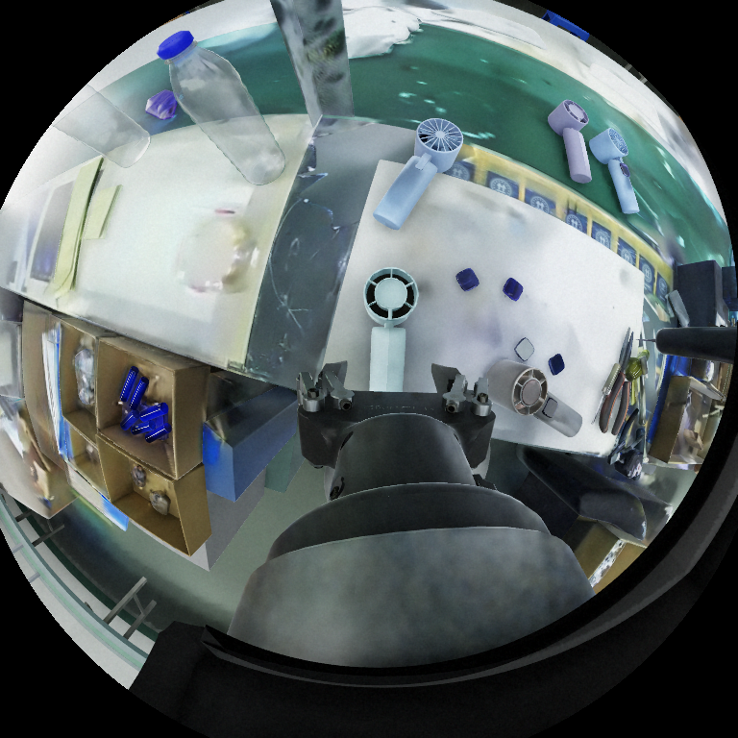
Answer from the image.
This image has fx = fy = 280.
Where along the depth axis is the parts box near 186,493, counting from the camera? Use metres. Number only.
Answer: 0.326
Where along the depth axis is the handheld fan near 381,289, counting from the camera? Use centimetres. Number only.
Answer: 25.2
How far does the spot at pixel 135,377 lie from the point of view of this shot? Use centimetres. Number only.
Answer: 34.5
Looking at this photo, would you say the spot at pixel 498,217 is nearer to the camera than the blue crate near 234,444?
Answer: yes
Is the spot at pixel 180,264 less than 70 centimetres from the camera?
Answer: yes
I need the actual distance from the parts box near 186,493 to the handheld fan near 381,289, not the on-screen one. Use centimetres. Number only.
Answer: 39.6
